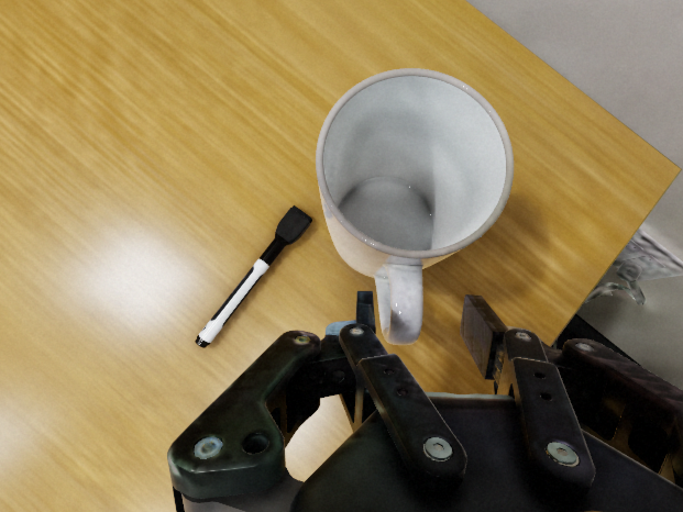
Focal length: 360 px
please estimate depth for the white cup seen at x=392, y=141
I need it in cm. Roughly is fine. ~23cm
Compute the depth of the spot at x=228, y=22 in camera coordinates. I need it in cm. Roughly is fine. ~31cm
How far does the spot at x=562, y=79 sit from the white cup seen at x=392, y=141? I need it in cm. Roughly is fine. ~19cm
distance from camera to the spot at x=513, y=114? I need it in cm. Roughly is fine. ~30cm
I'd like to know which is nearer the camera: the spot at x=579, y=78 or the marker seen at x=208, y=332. the marker seen at x=208, y=332
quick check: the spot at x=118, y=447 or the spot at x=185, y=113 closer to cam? the spot at x=118, y=447
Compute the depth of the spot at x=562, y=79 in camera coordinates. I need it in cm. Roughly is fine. ~30cm
